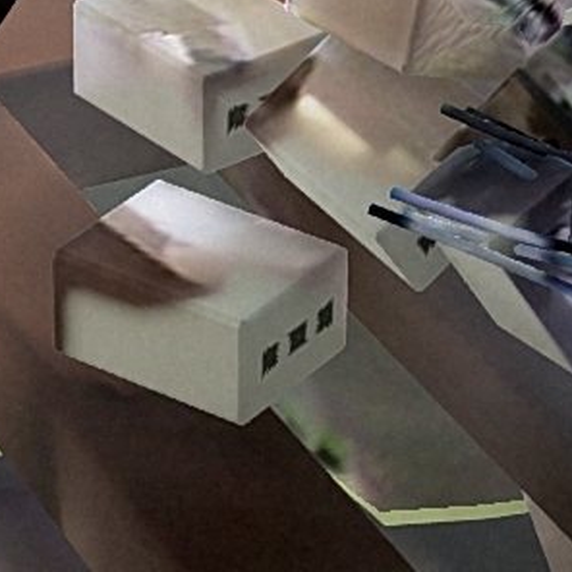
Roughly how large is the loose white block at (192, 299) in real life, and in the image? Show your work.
Physical size ≈ 4.1 cm
Edge pixels: (56, 249), (337, 353)
Apparent size = √((337 − 56)² + (353 − 249)²) = 300 px
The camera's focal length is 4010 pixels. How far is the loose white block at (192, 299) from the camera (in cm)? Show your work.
Depth = focal length × physical size / apparent size = 4010 × 4.1 / 300 = 54.8 cm
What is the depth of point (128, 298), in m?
0.53
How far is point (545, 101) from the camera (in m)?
0.53
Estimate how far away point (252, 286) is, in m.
0.53
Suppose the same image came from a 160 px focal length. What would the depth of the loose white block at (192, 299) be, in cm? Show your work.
Depth = focal length × physical size / apparent size = 160 × 4.1 / 300 = 2.2 cm
